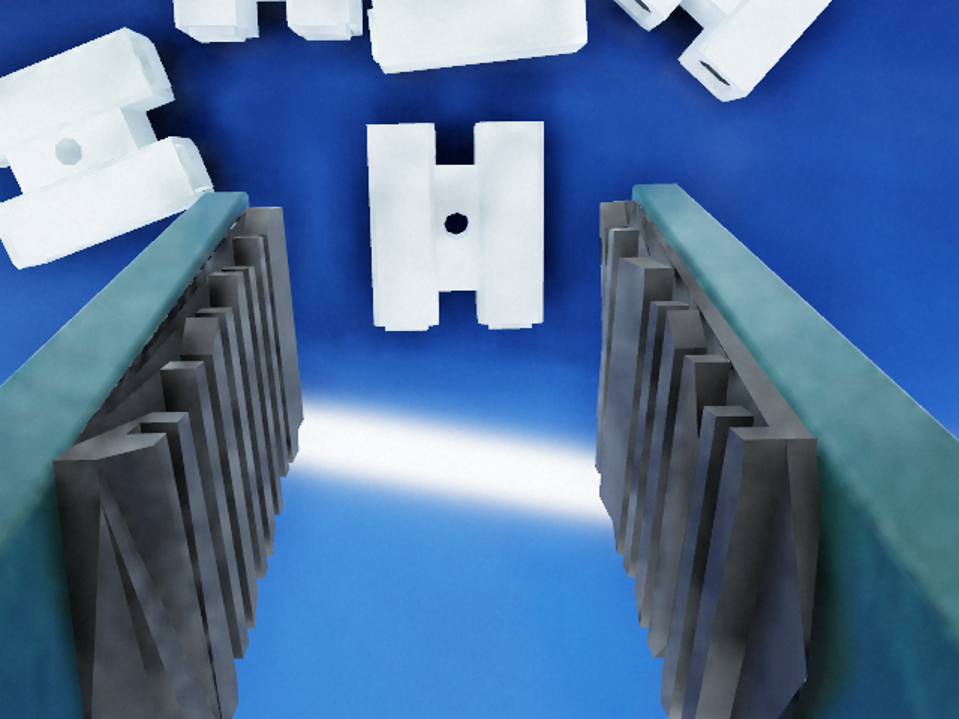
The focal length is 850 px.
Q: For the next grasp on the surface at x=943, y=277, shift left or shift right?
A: right
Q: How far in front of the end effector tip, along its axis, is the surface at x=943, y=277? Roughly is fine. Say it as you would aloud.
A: one centimetre
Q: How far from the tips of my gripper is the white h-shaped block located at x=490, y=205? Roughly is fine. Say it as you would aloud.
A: one centimetre
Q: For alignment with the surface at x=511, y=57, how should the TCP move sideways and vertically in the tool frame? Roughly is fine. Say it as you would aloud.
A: right one centimetre, up two centimetres
